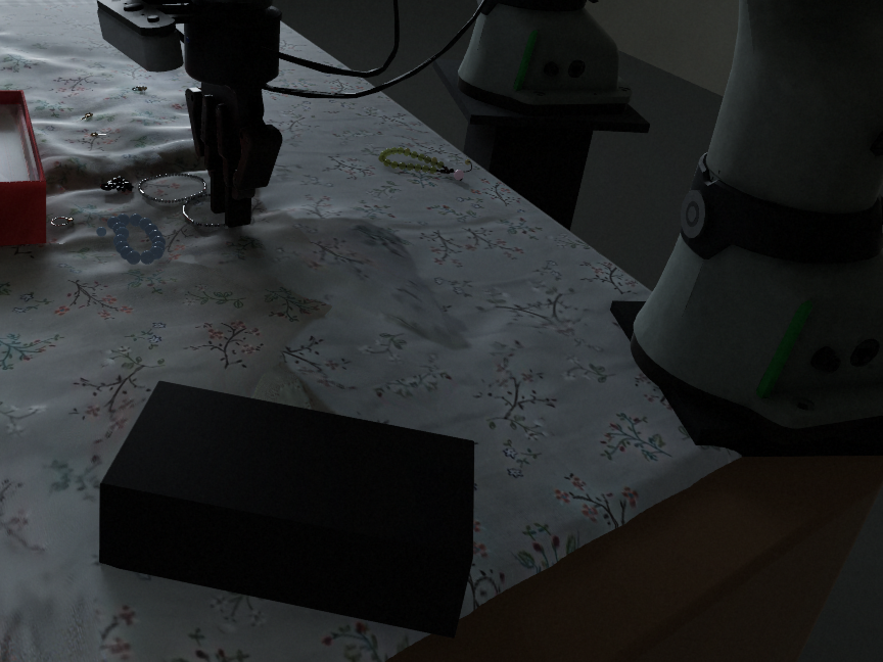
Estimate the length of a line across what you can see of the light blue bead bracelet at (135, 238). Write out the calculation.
Real span ~ 4.1 cm
Endpoints: (114, 246), (159, 230)
Apparent span = sqrt((159 - 114)**2 + (246 - 230)**2) = 48 px
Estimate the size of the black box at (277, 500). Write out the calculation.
Real span ~ 18.4 cm
Endpoints: (110, 466), (473, 541)
Apparent span = sqrt((473 - 110)**2 + (541 - 466)**2) = 371 px
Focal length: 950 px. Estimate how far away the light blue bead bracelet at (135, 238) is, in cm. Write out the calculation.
Distance from the camera = focal length * real span / apparent span = 950 * 4.1 / 48 = 81.1 cm
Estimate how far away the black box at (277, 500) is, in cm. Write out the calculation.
Distance from the camera = focal length * real span / apparent span = 950 * 18.4 / 371 = 47.1 cm
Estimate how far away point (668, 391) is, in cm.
67.8
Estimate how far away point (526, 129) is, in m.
1.216
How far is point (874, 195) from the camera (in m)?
0.605
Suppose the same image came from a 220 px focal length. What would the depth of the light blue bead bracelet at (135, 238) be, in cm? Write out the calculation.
Distance from the camera = focal length * real span / apparent span = 220 * 4.1 / 48 = 18.8 cm
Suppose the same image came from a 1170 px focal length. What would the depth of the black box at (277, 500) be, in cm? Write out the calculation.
Distance from the camera = focal length * real span / apparent span = 1170 * 18.4 / 371 = 58.0 cm
